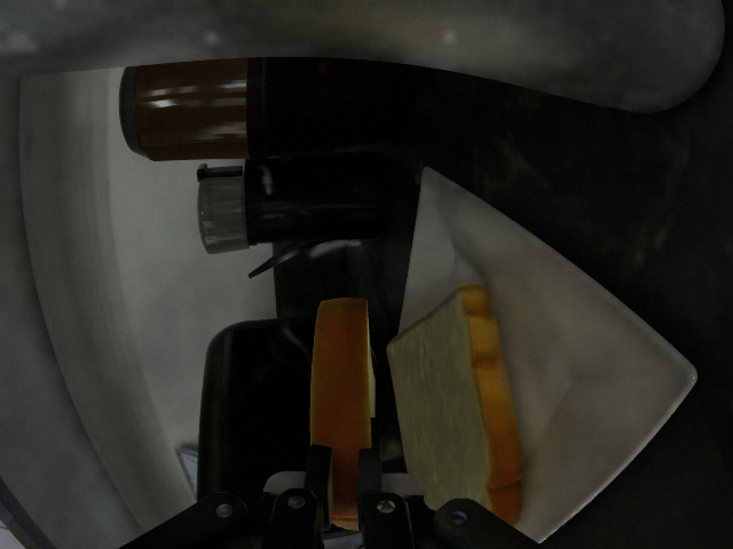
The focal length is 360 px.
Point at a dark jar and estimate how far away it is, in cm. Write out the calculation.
Pixel: (335, 185)
Edges: (245, 201), (386, 192)
Apparent span = sqrt((386 - 245)^2 + (201 - 192)^2) = 141 px
True span: about 12.6 cm
Distance = focal length * true span / apparent span = 360 * 12.6 / 141 = 32.2 cm
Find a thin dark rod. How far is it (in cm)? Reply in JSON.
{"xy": [270, 264], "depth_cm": 35.3}
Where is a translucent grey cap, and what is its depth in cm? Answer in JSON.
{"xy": [229, 195], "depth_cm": 28.9}
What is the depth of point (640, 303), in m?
0.09
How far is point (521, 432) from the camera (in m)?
0.15
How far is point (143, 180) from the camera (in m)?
0.42
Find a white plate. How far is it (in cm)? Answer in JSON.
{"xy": [605, 406], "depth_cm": 9.6}
